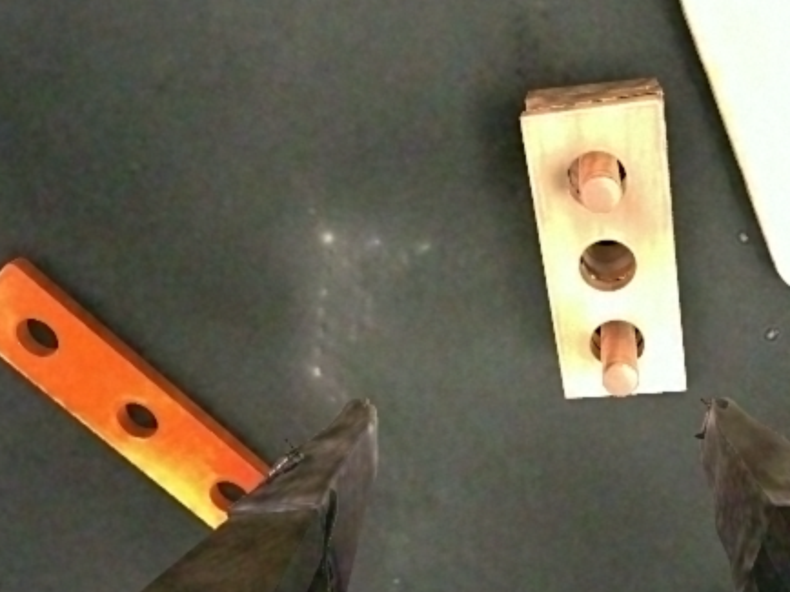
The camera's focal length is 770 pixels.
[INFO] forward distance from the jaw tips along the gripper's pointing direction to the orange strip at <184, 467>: 5.5 cm
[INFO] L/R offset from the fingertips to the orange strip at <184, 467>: 10.3 cm left
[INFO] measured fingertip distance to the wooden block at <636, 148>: 6.0 cm
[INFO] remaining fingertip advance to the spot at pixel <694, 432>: 5.1 cm
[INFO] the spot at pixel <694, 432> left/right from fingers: 4.7 cm right
